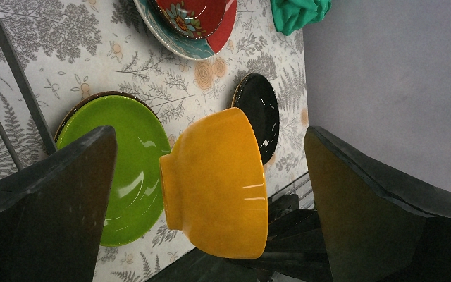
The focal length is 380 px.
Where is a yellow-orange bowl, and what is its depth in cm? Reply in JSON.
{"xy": [193, 189], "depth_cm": 23.4}
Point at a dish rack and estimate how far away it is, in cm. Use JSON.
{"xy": [51, 148], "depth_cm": 22.8}
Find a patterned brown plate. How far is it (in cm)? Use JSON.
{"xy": [74, 109], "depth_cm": 34.3}
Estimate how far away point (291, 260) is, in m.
0.263
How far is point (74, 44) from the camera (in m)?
0.366
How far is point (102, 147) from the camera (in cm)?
13.0
